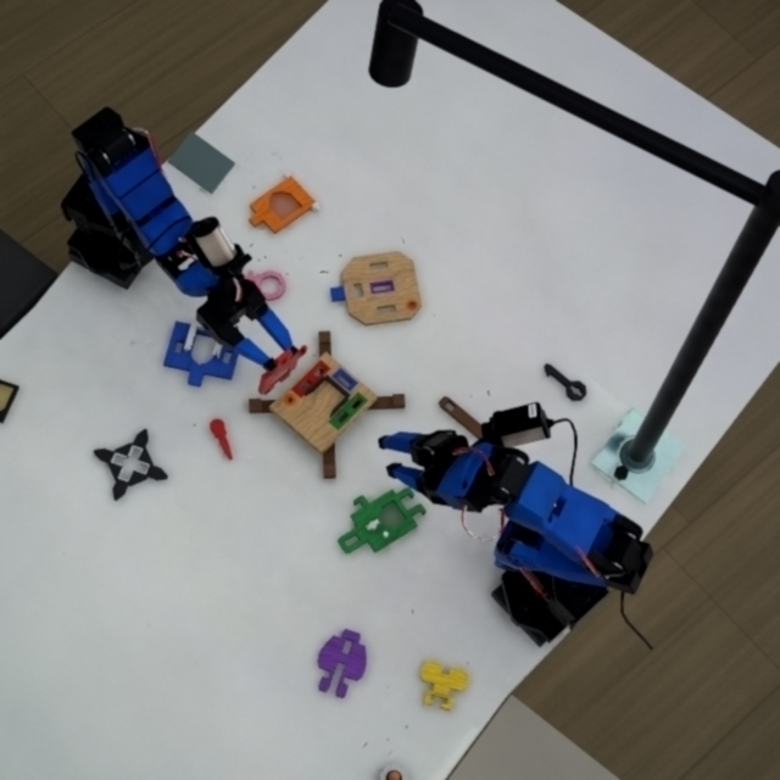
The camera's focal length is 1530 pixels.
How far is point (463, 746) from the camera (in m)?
1.60
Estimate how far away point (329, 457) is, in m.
1.71
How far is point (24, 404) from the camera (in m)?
1.73
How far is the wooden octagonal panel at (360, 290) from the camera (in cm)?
179.1
